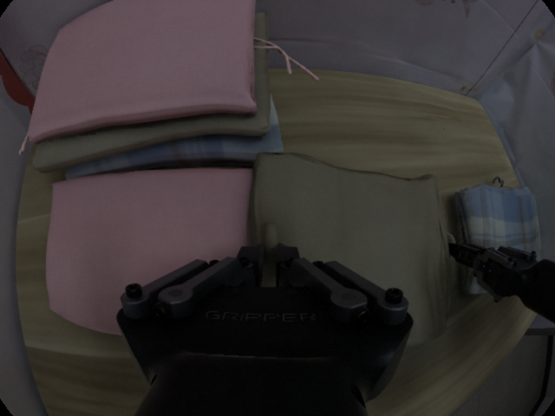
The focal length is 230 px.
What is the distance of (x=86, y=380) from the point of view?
0.484 ft

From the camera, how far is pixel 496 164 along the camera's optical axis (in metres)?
0.356

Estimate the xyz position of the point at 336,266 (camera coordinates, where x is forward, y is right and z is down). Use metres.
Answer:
(0.085, 0.022, 0.022)

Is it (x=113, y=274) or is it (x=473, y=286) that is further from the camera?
(x=473, y=286)

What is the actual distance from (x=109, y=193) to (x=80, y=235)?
5.3 cm

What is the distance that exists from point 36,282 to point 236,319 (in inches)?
12.37

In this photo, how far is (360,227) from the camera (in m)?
0.216

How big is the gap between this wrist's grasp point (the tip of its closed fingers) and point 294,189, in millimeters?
58

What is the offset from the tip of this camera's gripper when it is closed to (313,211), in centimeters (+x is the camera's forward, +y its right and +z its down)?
(3.3, 3.7, -2.4)

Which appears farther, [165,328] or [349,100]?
[349,100]

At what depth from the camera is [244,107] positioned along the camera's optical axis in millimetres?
166

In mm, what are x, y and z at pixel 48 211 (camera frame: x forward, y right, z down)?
(195, -296, 5)

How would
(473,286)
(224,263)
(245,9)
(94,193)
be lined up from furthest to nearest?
(473,286)
(94,193)
(245,9)
(224,263)

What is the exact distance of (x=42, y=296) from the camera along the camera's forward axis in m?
0.164

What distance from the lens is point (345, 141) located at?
11.23 inches

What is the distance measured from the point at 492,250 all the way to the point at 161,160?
0.352 metres

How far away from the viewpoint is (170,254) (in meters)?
0.184

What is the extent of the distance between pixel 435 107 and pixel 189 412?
520 millimetres

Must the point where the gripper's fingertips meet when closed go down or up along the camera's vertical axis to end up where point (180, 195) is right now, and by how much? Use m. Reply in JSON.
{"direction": "up", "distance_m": 0.039}

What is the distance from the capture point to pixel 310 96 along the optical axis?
30.0 centimetres

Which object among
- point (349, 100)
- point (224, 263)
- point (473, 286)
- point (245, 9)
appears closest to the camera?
point (224, 263)

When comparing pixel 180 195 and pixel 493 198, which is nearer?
pixel 180 195

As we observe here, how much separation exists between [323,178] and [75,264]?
0.867ft

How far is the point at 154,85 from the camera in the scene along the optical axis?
0.145m

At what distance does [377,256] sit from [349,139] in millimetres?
159

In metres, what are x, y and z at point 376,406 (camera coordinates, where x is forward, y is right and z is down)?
(0.190, 0.120, 0.241)

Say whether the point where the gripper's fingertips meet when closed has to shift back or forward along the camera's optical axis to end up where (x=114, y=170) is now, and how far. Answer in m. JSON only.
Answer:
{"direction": "forward", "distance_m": 0.038}
